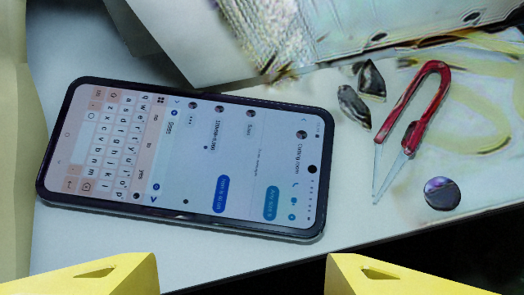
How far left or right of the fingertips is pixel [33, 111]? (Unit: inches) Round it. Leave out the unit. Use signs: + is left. 5
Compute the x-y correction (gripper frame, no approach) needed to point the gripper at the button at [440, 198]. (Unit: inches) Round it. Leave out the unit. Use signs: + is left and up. [-4, -3]
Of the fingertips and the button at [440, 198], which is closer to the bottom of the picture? the fingertips
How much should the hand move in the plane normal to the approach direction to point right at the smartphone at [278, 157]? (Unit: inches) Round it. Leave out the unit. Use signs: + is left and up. [-1, -2]
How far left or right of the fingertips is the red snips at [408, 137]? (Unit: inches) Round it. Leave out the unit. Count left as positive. -4
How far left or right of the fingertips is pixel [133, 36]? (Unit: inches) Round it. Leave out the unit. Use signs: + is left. 3
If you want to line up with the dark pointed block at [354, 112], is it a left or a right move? right
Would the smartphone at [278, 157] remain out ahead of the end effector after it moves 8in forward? nope
